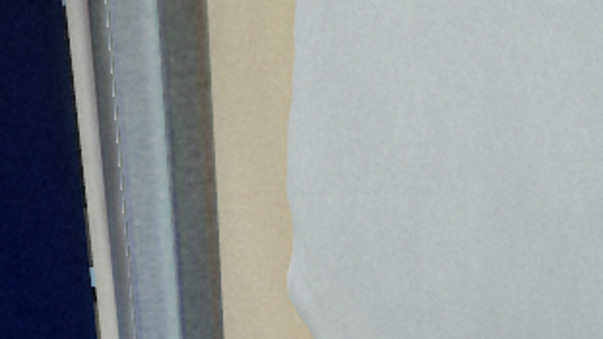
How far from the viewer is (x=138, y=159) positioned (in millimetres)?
833

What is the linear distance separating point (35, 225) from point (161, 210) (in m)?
0.09

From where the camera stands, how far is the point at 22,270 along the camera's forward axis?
88.2cm

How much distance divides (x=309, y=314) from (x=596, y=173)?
0.13m

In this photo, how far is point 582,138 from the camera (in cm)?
14.5

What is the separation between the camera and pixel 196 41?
81.0cm

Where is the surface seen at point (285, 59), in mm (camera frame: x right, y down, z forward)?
(-8, -56, 619)

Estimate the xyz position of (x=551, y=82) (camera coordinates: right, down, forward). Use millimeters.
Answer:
(32, -11, 152)

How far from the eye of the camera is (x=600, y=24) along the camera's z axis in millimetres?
138

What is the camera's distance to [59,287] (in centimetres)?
89.7

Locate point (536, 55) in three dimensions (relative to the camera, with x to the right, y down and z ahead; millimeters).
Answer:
(30, -15, 156)

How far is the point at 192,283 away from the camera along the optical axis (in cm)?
88.4

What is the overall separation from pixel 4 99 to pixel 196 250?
16.7 cm

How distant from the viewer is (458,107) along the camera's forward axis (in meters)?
0.18

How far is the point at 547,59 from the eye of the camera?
153 millimetres
